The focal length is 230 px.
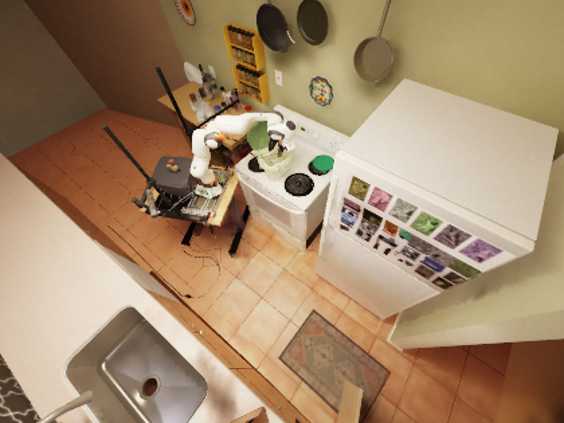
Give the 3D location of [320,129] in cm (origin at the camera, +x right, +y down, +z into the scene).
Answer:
(31.3, -66.8, 185.2)

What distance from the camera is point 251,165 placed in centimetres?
202.7

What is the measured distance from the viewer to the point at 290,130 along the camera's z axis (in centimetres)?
143.0

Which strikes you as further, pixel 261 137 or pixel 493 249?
pixel 261 137

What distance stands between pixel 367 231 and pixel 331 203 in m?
0.248

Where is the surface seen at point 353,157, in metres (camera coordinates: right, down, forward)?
(0.299, -0.224, 0.935)

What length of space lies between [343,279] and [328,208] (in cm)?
96.6

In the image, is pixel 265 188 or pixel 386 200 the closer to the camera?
pixel 386 200

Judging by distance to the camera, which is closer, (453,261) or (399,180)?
(399,180)

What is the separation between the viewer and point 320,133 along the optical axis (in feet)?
6.131

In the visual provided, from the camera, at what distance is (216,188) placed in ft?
6.487

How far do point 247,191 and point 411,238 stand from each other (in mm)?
1567

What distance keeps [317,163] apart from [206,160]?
2.917 feet

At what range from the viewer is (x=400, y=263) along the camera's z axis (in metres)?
1.201

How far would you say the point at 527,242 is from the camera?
2.261ft

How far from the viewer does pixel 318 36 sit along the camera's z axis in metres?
1.423

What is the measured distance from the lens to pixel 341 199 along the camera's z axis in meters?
1.141
